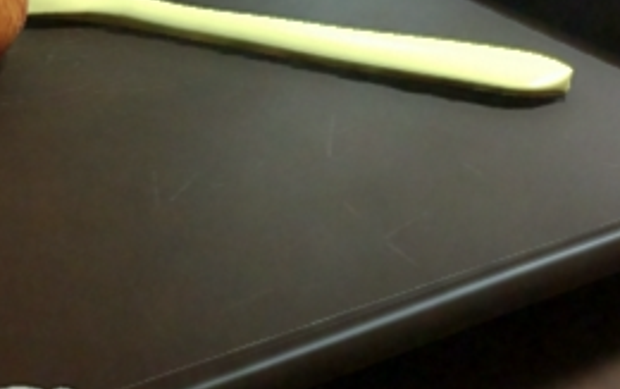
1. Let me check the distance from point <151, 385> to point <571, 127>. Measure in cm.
Around 10.8 cm.
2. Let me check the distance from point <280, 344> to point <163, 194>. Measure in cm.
Around 6.1 cm.
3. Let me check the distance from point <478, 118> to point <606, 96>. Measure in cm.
Around 2.9 cm.
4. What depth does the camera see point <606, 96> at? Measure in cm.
Around 18.1 cm.
